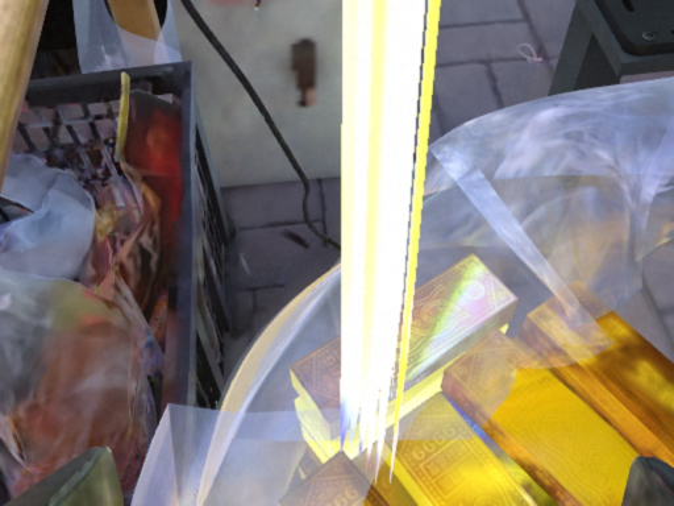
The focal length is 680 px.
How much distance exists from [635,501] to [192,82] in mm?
691

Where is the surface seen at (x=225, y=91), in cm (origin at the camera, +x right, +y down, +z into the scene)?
(-13.5, -19.6, 82.1)

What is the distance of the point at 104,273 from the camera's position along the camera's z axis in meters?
0.838

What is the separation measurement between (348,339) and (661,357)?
0.422 m

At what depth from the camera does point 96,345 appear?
607 mm

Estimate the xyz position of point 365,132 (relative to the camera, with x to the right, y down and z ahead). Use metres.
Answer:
(0.007, -0.029, 0.165)

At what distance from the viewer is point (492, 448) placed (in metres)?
0.538

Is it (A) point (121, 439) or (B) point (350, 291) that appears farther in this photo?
(A) point (121, 439)

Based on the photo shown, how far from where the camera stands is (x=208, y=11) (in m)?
0.705

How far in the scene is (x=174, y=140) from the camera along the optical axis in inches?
25.75

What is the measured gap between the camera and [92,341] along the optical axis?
1.992 feet

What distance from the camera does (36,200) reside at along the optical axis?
31.70 inches

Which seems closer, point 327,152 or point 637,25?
point 637,25

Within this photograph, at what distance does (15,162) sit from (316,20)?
1.267 ft

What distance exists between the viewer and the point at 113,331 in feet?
2.024

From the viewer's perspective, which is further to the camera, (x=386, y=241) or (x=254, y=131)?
(x=254, y=131)

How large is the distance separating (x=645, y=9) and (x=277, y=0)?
1.185 feet
